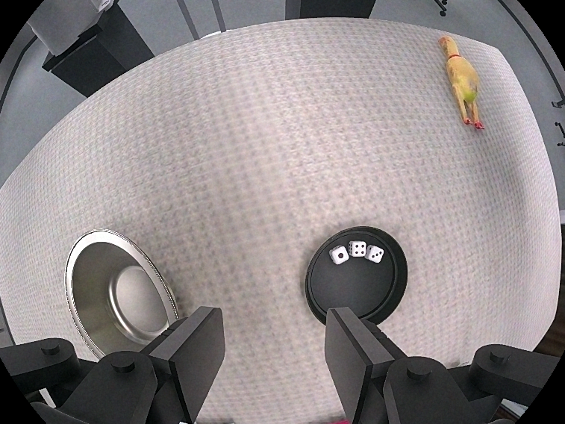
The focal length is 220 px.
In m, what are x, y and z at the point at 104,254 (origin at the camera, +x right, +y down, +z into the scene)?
(-0.151, 0.036, 0.139)

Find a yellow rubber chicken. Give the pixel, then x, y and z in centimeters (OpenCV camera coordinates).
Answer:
(464, 80), at (20.9, -15.0, 15.5)

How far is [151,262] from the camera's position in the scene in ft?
0.391

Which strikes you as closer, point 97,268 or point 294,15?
point 97,268

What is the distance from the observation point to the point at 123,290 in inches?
6.30

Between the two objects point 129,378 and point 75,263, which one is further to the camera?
point 75,263

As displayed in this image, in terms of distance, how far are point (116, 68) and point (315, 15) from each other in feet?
1.329

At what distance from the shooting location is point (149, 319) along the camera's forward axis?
0.159 m

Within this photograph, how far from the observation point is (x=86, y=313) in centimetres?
12.7

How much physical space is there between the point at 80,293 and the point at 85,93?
1.549 ft

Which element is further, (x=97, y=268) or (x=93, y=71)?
(x=93, y=71)

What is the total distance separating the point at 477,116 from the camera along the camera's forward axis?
0.556ft

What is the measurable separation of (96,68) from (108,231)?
41.4 centimetres

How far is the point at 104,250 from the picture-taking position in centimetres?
13.5

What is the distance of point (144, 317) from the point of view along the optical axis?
15.9 cm

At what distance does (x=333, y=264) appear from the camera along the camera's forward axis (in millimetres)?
162

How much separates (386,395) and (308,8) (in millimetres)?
459

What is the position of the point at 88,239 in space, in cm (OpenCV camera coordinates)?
(-15.0, 2.2, 12.1)
